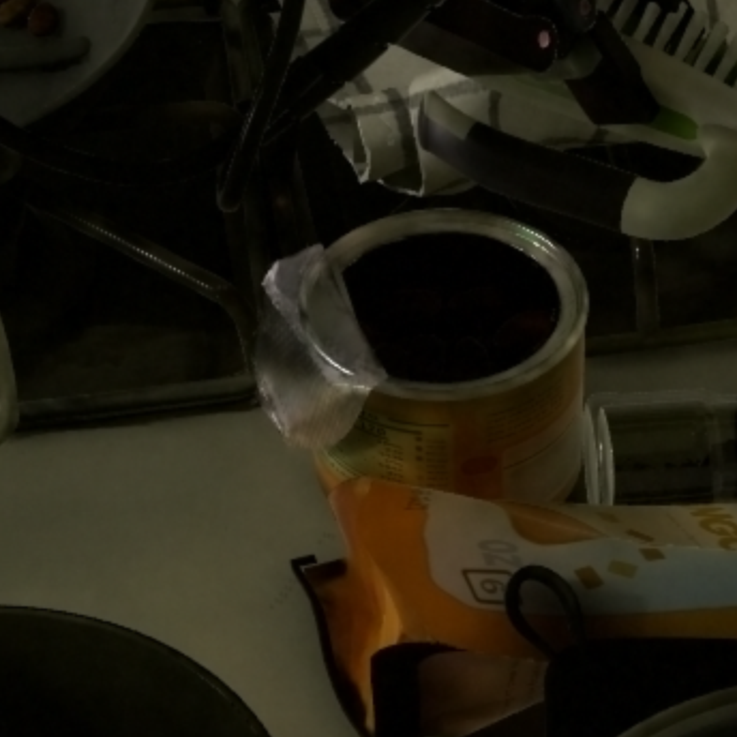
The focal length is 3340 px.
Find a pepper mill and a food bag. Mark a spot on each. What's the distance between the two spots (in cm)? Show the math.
Pepper mill: at (729, 446), depth ≈ 98.5 cm
Food bag: at (403, 663), depth ≈ 87.9 cm
Offset in the image plane ≈ 9.9 cm
Depth offset = 98.5 − 87.9 = 10.6 cm
Distance = √(offset in the image plane² + depth offset²) = √(9.9² + 10.6²) = 14.5 cm
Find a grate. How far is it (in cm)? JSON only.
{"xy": [101, 228], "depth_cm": 105.6}
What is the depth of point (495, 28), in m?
0.83
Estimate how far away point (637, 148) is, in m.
1.13
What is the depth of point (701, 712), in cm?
86.5
